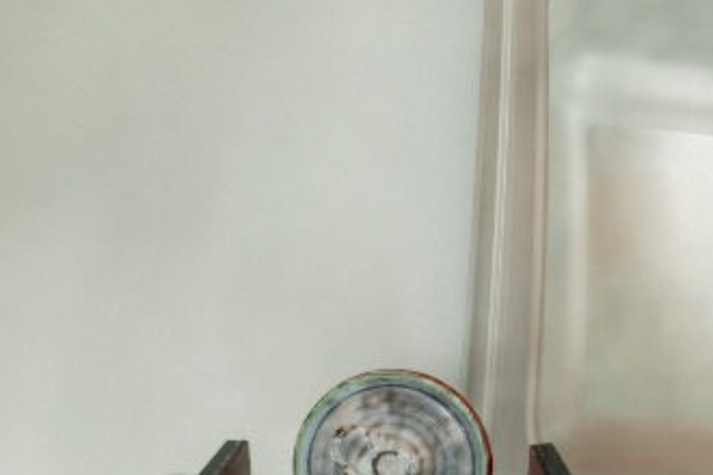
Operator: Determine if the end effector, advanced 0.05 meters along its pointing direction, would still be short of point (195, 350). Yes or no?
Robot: Yes
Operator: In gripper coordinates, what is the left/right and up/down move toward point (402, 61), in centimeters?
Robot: 0.2 right, then 15.4 up
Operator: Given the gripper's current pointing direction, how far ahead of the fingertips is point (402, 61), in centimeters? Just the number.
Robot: 13.0
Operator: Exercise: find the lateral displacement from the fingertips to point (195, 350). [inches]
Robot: 3.6 left
